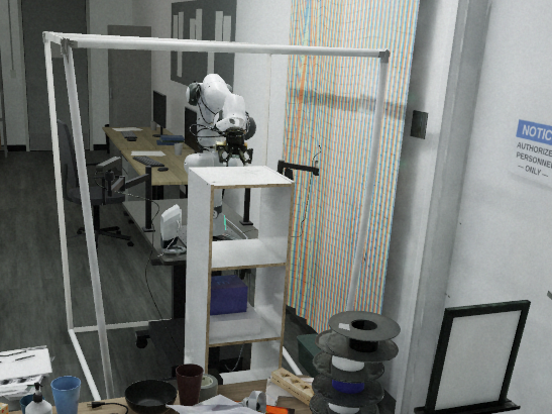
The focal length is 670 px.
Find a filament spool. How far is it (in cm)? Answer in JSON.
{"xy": [324, 364], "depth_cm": 194.1}
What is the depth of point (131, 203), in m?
4.006
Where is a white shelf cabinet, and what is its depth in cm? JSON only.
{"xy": [233, 253], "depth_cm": 253.0}
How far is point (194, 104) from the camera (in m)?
3.127
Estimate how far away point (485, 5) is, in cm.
282.6
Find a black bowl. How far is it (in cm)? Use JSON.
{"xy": [160, 395], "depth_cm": 224.0}
